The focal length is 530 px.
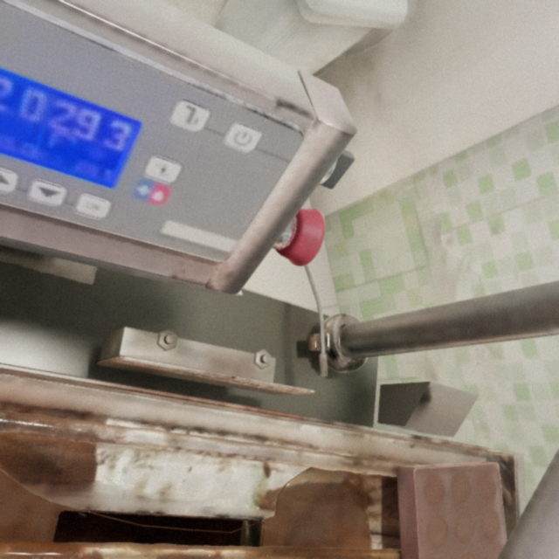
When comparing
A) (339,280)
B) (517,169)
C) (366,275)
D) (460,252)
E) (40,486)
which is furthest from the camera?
(339,280)

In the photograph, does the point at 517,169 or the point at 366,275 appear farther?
the point at 366,275

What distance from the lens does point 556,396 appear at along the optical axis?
53.55 inches

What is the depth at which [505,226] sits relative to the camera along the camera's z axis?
4.662 feet

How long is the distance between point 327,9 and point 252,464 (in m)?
1.23

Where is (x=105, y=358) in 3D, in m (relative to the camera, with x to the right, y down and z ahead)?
(-0.142, 0.064, 0.430)

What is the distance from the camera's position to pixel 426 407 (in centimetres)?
61.3

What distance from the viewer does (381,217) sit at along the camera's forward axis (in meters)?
1.79

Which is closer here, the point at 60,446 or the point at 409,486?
the point at 60,446

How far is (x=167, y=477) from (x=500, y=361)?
4.108ft

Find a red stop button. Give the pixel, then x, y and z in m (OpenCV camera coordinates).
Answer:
(310, 244), at (0.019, -0.021, 0.316)

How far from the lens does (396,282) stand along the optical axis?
1.76m

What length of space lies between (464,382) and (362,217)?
649mm

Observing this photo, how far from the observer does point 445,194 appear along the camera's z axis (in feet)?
5.13

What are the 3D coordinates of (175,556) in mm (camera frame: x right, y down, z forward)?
(-80, 215, 410)

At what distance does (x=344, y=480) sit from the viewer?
544 millimetres

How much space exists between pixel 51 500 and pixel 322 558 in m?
0.24

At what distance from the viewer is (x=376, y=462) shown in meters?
0.54
